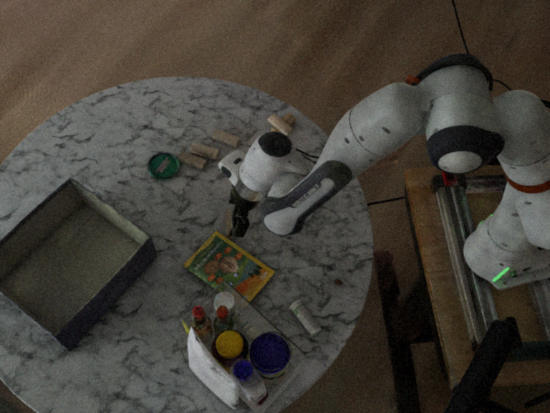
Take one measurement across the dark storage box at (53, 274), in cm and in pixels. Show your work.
Real size ≈ 32.4 cm
Endpoints: (21, 311), (115, 208)
Size in pixels = √((115 - 21)² + (311 - 208)²) = 139 px
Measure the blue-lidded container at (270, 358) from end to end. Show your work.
Real size ≈ 8.6 cm
Endpoints: (249, 353), (290, 353)
Size in pixels = 290 - 249 = 41 px
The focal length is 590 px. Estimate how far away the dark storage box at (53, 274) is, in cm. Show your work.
Depth = focal length · real size / size in pixels = 590 · 32.4 / 139 = 137.5 cm
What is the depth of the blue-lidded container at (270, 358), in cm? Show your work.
Depth = focal length · real size / size in pixels = 590 · 8.6 / 41 = 123.8 cm
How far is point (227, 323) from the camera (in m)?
1.278
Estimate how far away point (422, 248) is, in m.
1.558
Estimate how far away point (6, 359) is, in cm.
135.6
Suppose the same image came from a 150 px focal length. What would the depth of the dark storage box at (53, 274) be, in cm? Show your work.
Depth = focal length · real size / size in pixels = 150 · 32.4 / 139 = 35.0 cm
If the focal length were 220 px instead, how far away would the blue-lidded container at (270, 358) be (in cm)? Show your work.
Depth = focal length · real size / size in pixels = 220 · 8.6 / 41 = 46.1 cm
